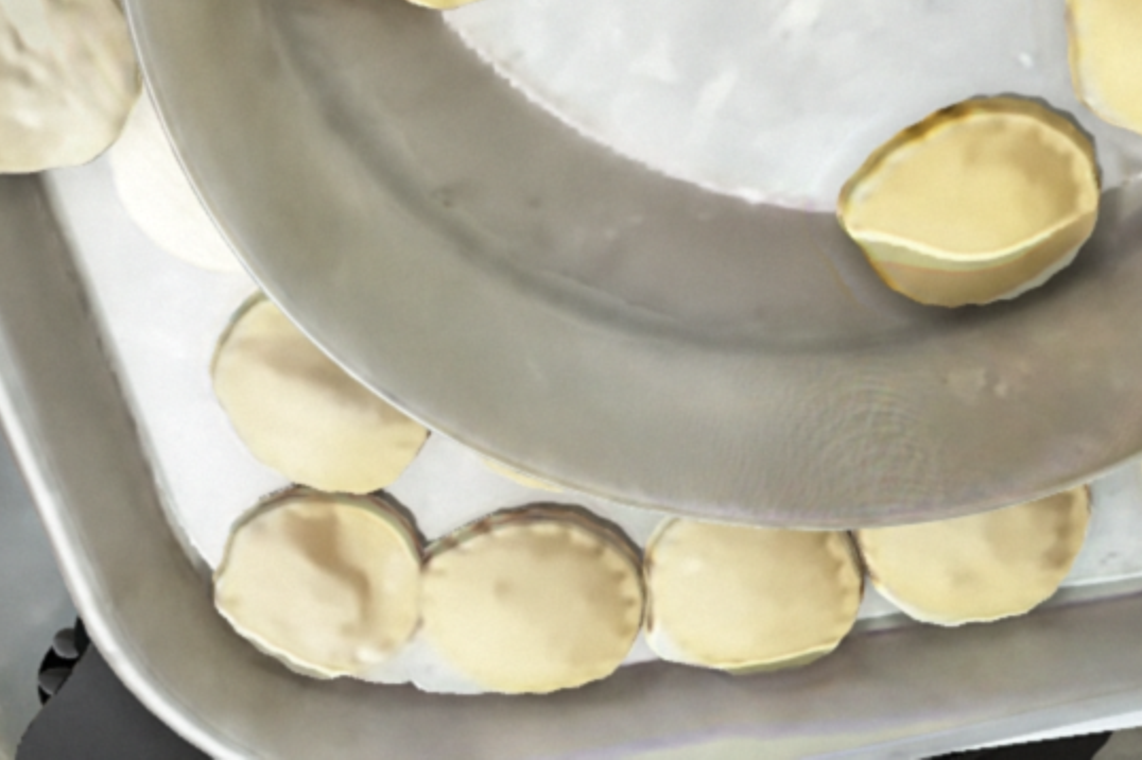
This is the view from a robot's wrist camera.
Q: I'd like to know the width of the pastry seen at <497, 635>.
A: 5.8 centimeters or so.
Q: Let me know the depth of the pastry seen at <497, 635>.
A: The camera is 42.0 centimeters from the pastry seen at <497, 635>.
